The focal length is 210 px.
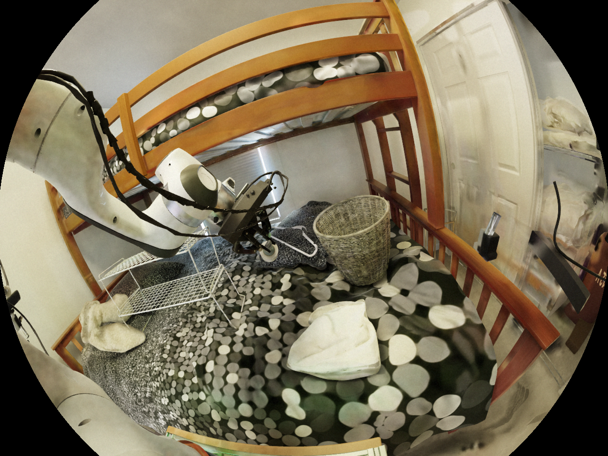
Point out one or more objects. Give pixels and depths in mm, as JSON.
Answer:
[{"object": "wicker basket", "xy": [336, 247], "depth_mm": 659}, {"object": "white wire shelf rack", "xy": [161, 308], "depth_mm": 654}]

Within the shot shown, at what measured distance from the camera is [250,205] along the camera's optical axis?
1.329 feet

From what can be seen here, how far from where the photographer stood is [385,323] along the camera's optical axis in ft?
1.771

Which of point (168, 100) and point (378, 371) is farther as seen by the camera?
point (168, 100)

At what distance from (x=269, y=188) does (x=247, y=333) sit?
1.770 ft

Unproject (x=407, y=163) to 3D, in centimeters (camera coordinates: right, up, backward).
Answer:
(51.3, 31.9, -92.9)

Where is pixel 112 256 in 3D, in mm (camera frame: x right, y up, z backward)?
(-1641, -243, -1276)

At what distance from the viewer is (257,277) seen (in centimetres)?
104.7

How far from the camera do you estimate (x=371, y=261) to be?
0.672 m

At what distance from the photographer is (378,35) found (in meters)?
0.454

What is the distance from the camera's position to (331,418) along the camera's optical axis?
1.220 ft

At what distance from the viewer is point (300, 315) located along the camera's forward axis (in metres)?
0.708

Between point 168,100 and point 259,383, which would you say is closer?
point 259,383

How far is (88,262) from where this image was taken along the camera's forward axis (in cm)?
100.3

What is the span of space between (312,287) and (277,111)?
65.2 centimetres

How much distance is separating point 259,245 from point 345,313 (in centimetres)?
28.5

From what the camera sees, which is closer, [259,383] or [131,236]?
[131,236]

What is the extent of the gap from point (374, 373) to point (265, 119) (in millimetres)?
775
